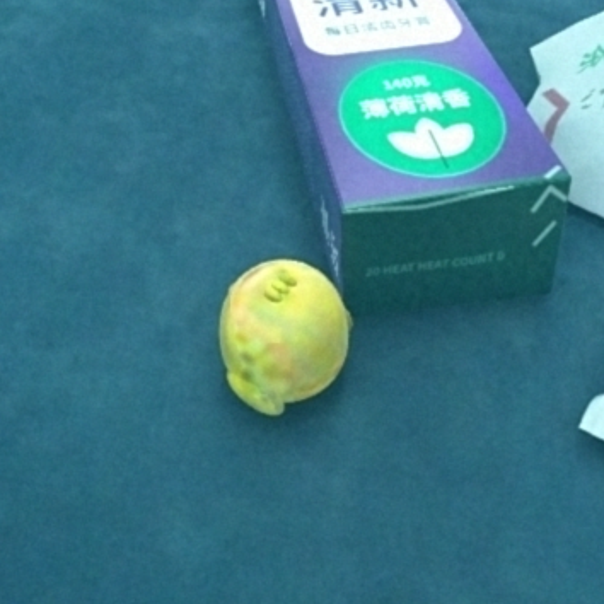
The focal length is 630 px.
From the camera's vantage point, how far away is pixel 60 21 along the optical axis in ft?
0.851

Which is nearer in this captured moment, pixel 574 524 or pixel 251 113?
pixel 574 524

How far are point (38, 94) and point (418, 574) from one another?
20.3 cm

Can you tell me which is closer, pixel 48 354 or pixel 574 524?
pixel 574 524

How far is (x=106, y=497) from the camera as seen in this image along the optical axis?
142 millimetres

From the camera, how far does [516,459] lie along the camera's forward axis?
145 millimetres

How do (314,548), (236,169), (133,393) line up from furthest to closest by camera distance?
(236,169)
(133,393)
(314,548)

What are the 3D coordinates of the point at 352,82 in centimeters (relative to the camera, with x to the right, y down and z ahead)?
(1.4, -6.1, 17.3)

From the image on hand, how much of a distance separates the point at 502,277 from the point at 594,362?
31 mm

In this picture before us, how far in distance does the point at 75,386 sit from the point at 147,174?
0.076 meters

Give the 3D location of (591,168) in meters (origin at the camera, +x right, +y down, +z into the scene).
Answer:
(0.086, -0.040, 0.184)

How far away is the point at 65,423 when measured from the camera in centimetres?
15.3

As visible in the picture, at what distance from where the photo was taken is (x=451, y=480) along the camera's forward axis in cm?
14.2

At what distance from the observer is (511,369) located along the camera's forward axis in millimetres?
158

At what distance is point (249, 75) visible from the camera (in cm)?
23.4

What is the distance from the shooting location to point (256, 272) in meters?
0.141

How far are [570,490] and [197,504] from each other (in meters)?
0.081

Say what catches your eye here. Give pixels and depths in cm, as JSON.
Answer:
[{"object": "small yellow lumpy toy", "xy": [261, 352], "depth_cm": 13.5}]
